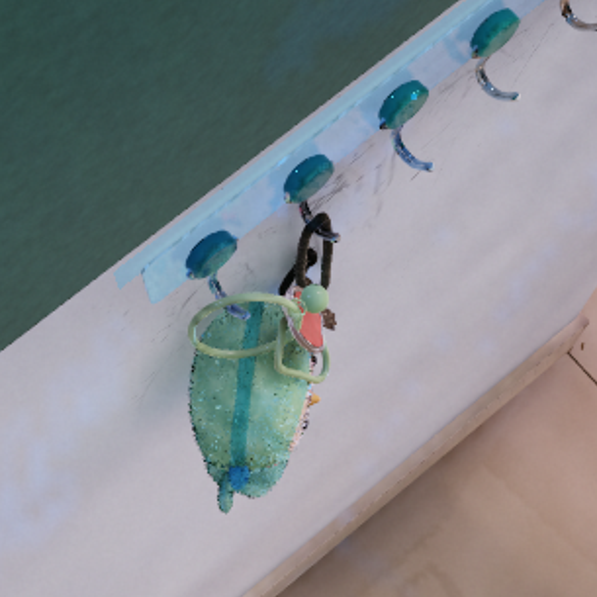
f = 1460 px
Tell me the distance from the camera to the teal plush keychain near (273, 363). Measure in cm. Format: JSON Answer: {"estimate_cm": 56.8}
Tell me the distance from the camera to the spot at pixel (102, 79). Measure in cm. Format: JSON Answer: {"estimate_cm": 35.8}
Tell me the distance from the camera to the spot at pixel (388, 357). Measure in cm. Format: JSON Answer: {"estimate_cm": 93.8}
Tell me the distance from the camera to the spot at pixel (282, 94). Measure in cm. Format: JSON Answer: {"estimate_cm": 45.0}
